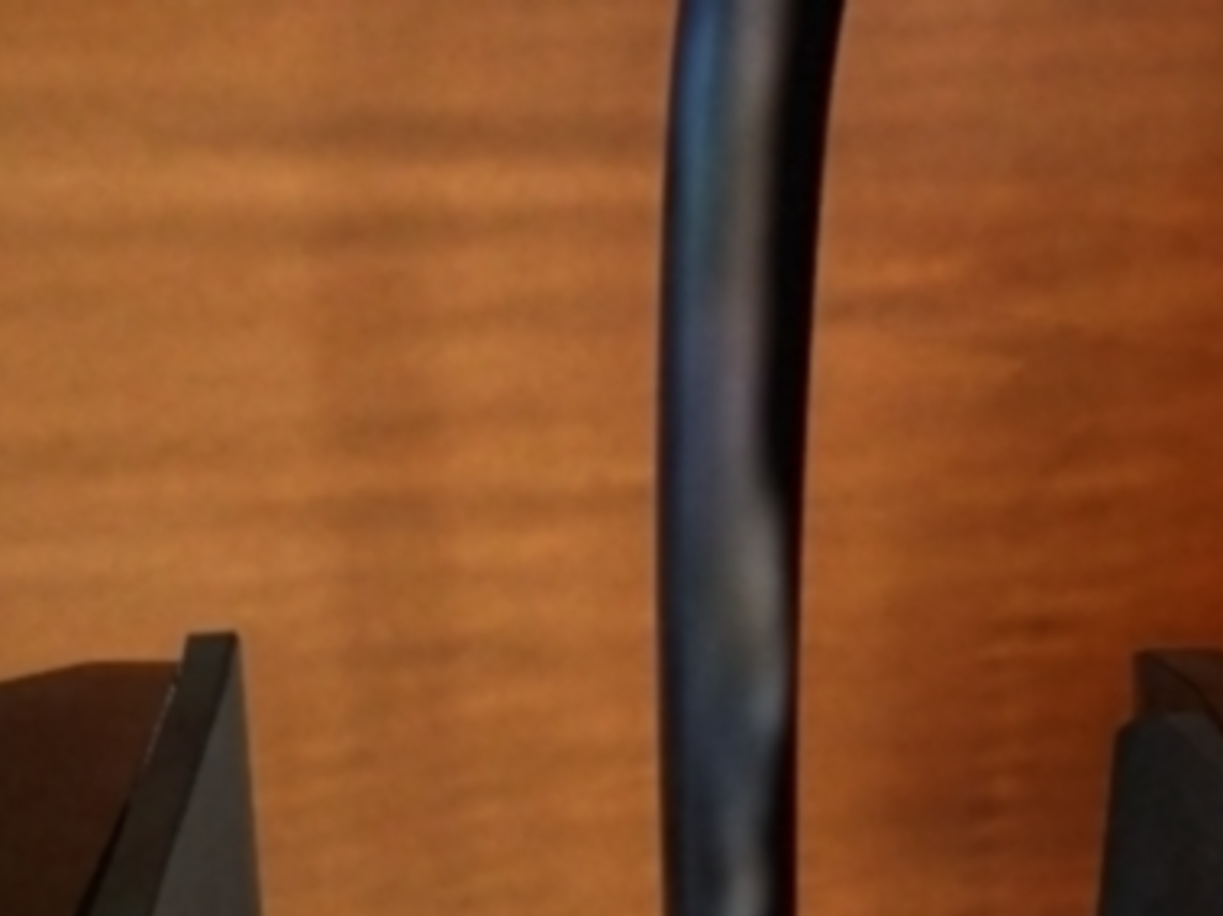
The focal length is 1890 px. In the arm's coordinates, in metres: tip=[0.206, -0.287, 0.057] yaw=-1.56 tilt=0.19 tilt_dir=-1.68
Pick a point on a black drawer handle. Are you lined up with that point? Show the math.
Black drawer handle: pixel (730, 179)
Going straight down, the gripper lands at: (508, 496)
Offset right in the picture: about 0.004 m
Offset up in the picture: about 0.030 m
Picture right, in the arm's axes = (cos(yaw), sin(yaw)) = (cos(-1.56), sin(-1.56)) = (0.011, -1.000)
Picture up, in the arm's axes = (-sin(yaw), cos(yaw)) = (1.000, 0.011)
Move = offset right * picture right + offset up * picture up = 0.004 * (0.011, -1.000) + 0.030 * (1.000, 0.011) = (0.030, -0.004) m
New position = tip + move = (0.206, -0.287) + (0.030, -0.004) = (0.236, -0.291) m
Length of the move = sqrt(0.030^2 + (-0.004)^2) = 0.030 m
Lined up (within 0.02 m)? 0.030 >= 0.02, so no
